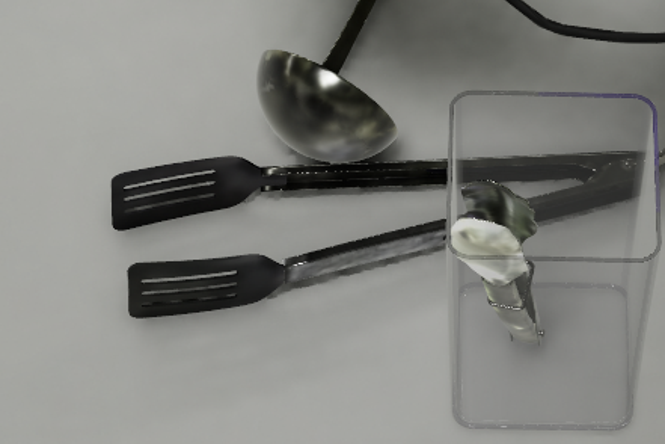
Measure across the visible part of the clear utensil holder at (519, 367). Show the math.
Actual size: about 10.3 cm
Edges: (446, 261), (658, 261)
Size in the image = 658 - 446 = 212 px
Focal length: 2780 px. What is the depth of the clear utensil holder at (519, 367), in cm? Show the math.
Depth = focal length * actual size / size in the image = 2780 * 10.3 / 212 = 135.1 cm
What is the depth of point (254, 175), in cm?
156.3
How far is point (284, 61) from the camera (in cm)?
154.2
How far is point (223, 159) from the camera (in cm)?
154.4
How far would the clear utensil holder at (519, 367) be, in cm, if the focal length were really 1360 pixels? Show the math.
Depth = focal length * actual size / size in the image = 1360 * 10.3 / 212 = 66.1 cm
